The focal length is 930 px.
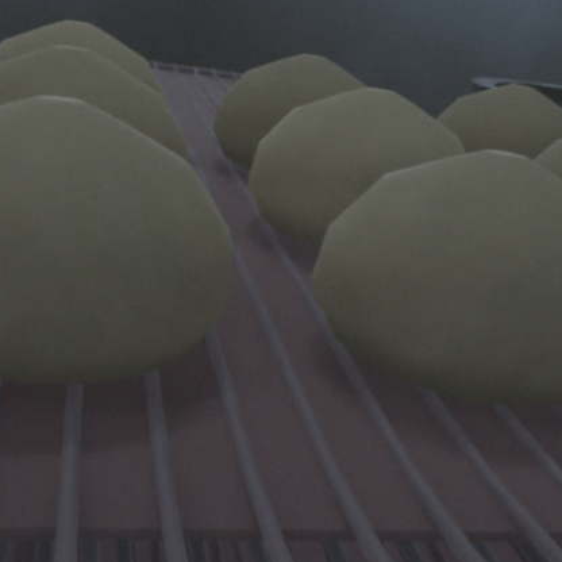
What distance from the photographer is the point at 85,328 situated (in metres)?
0.15

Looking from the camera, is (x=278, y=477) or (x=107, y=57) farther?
(x=107, y=57)

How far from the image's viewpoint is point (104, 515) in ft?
0.44

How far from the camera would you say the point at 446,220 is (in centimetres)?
17.8

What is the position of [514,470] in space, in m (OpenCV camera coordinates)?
(0.042, 0.034, 0.164)

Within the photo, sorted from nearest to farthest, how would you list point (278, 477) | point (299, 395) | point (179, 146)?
point (278, 477) → point (299, 395) → point (179, 146)

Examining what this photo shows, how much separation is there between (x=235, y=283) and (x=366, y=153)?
5.5cm

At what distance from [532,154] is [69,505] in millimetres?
282

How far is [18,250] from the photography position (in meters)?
0.15

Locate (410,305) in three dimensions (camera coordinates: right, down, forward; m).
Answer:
(0.025, 0.005, 0.176)

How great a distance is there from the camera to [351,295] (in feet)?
0.61

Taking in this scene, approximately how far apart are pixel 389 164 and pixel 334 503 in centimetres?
13.6

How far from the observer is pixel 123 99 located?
0.824 feet

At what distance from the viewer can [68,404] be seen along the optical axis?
0.16 m

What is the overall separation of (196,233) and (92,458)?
0.04 meters

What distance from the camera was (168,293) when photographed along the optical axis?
6.37 inches

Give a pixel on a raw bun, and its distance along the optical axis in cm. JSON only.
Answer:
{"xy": [99, 260], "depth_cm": 15.4}
